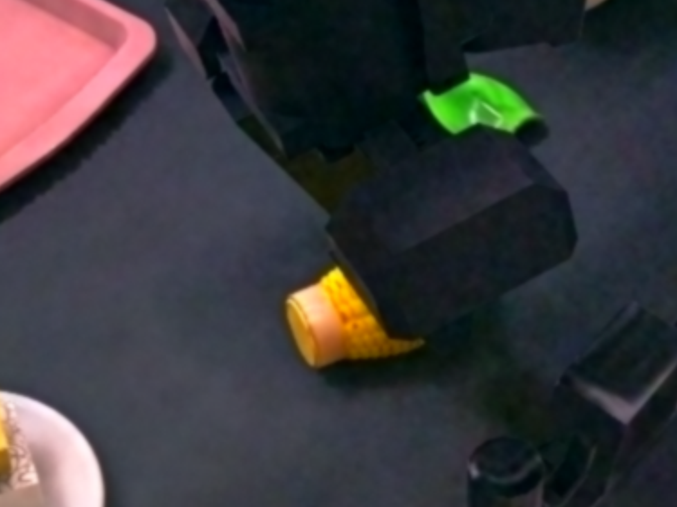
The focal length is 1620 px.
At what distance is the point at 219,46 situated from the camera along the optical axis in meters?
0.550

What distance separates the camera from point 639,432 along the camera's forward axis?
0.513m

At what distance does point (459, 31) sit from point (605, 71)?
20.9 cm

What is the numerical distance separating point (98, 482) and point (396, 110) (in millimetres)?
156

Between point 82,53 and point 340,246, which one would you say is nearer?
point 340,246

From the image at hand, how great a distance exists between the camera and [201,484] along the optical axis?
540 millimetres

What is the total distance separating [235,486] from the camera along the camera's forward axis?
539 mm

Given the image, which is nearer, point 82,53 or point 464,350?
point 464,350

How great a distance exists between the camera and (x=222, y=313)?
0.593 meters

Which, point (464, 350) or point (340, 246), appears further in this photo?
point (464, 350)

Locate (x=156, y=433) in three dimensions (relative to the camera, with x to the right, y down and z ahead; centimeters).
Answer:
(-6.2, 6.2, 55.6)

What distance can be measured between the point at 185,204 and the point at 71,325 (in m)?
0.071

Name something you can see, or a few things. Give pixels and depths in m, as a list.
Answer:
- toy food block (17, 495): 0.511 m

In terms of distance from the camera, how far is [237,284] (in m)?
0.602

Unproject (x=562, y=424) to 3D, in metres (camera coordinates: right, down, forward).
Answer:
(0.071, 0.054, 0.509)

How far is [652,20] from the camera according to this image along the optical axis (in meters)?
0.696

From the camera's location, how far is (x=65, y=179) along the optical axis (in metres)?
0.645

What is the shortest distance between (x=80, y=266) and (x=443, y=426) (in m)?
0.155
